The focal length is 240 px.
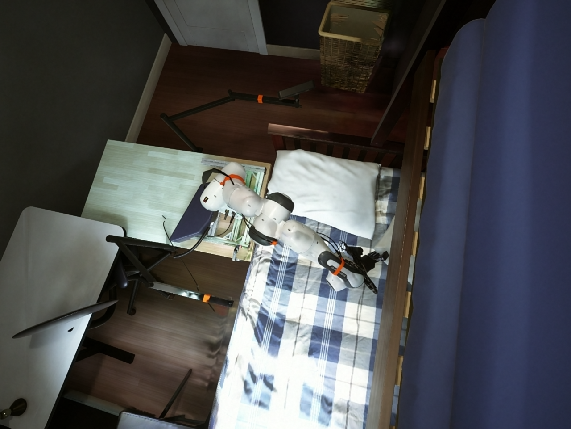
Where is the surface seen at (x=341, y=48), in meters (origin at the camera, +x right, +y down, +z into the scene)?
(0.440, -1.302, 1.907)

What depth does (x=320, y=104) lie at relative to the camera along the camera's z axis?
2353 mm

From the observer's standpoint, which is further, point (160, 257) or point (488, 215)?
point (160, 257)

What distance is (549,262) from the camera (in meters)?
0.345

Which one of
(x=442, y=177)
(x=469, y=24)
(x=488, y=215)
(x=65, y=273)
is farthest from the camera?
(x=65, y=273)

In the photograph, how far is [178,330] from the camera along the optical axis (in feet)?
6.691

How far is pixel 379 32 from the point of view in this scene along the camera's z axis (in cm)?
193.6

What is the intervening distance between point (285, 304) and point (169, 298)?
1.211m

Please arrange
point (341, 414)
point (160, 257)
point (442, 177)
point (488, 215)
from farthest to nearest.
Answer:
point (160, 257)
point (341, 414)
point (442, 177)
point (488, 215)

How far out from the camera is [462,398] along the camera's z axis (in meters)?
0.389

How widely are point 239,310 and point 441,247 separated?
1.224 meters

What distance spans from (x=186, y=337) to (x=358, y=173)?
1.877 meters

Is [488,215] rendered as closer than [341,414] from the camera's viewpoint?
Yes

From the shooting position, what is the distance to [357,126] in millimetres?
2272

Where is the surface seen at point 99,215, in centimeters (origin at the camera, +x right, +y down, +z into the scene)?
(-120.2, 0.7, 157.1)

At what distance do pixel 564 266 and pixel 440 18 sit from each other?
0.648 metres

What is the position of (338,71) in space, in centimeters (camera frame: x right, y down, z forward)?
(47.2, -126.6, 215.0)

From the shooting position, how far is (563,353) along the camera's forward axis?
0.319m

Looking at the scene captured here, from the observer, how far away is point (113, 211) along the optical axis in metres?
1.568

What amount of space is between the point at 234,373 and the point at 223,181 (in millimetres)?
1057

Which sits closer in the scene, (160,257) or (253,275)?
(253,275)

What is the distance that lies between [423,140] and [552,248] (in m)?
0.386

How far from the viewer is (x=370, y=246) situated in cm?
138.3
